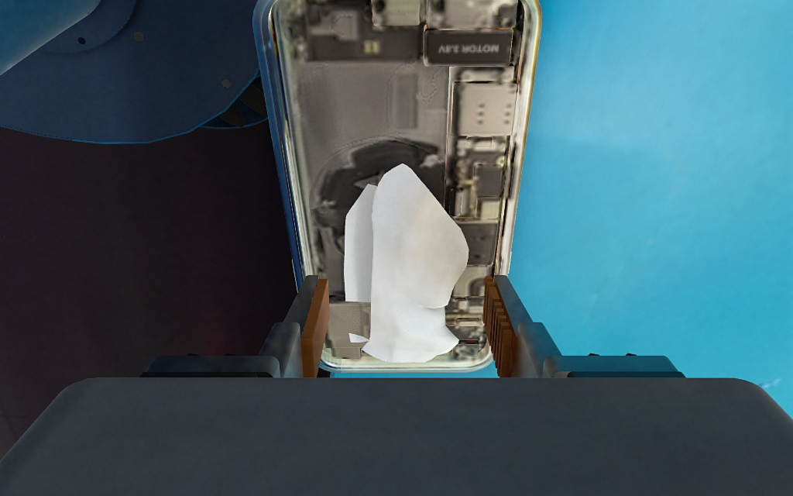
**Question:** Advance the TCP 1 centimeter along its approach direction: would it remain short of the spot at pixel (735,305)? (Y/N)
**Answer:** Y

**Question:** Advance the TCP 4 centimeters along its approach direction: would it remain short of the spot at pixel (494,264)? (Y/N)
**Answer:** N

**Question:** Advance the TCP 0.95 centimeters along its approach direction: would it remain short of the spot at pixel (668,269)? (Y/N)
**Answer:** Y

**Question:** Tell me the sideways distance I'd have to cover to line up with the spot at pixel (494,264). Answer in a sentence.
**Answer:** With respect to the gripper tips, the lateral displacement of the spot at pixel (494,264) is 3.1 centimeters to the right.

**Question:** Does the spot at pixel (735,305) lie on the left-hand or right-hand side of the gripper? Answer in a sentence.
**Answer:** With the gripper as reference, the spot at pixel (735,305) sits to the right.

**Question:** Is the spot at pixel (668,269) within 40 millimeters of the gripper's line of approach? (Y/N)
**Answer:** N

